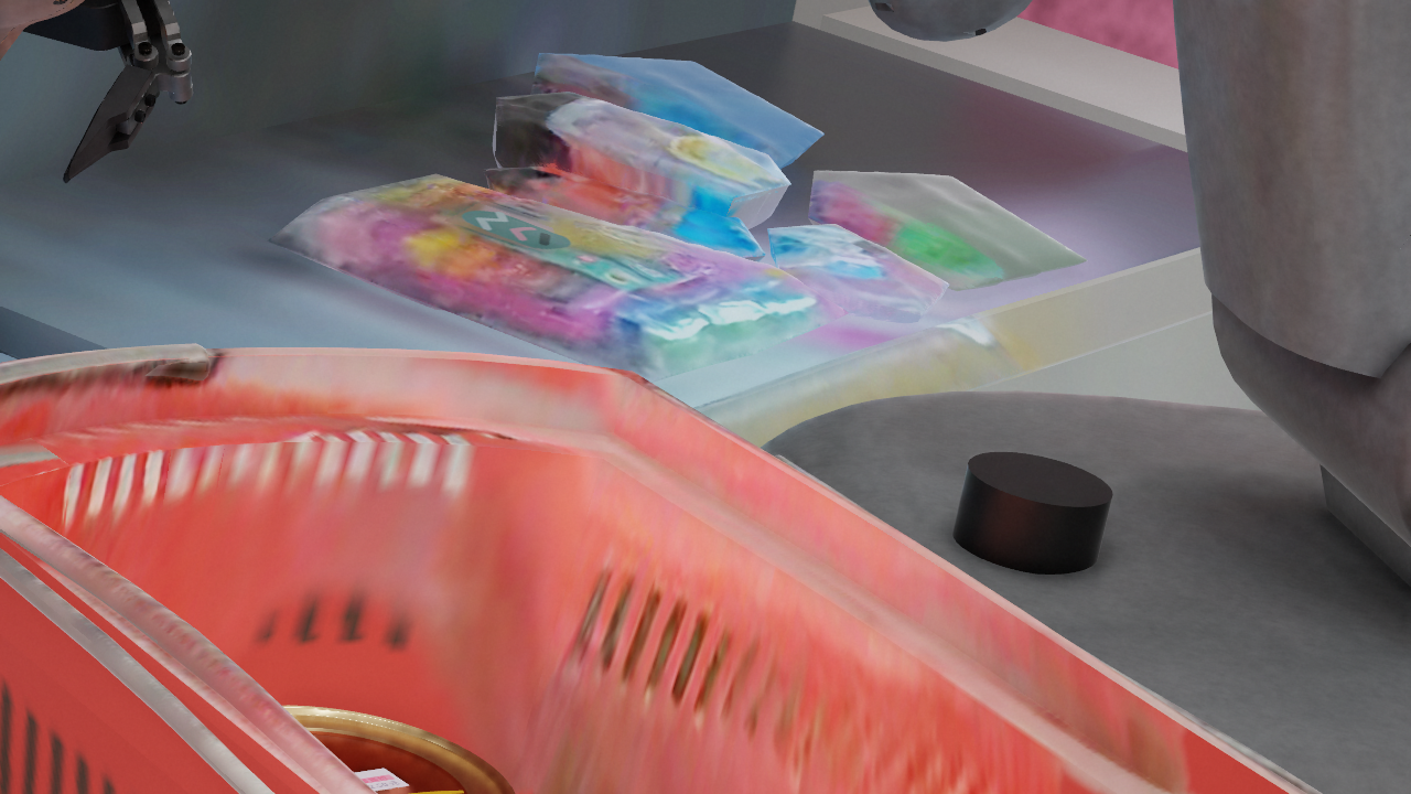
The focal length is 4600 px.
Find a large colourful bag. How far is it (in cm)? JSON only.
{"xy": [569, 266], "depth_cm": 224.2}
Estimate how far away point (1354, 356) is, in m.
1.804
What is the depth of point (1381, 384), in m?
1.806
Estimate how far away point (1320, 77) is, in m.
1.752
